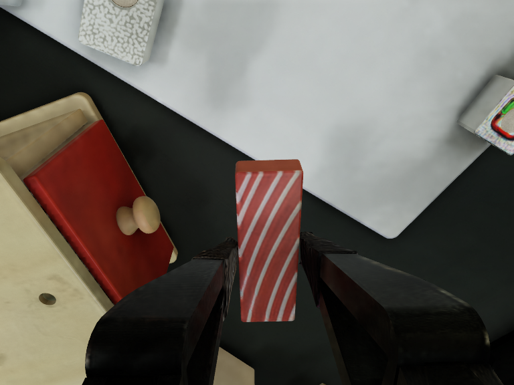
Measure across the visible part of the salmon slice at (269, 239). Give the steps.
Physical size ≈ 2.4 cm
Endpoints: (237, 241), (299, 239)
Size in pixels = √((299 - 237)² + (241 - 239)²) = 62 px
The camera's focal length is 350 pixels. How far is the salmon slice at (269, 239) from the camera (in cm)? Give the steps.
Depth = focal length · physical size / size in pixels = 350 · 2.4 / 62 = 13.5 cm
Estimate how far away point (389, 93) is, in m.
0.238
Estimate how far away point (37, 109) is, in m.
0.233
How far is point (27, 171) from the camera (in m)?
0.172
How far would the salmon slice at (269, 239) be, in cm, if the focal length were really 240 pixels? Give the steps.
Depth = focal length · physical size / size in pixels = 240 · 2.4 / 62 = 9.3 cm
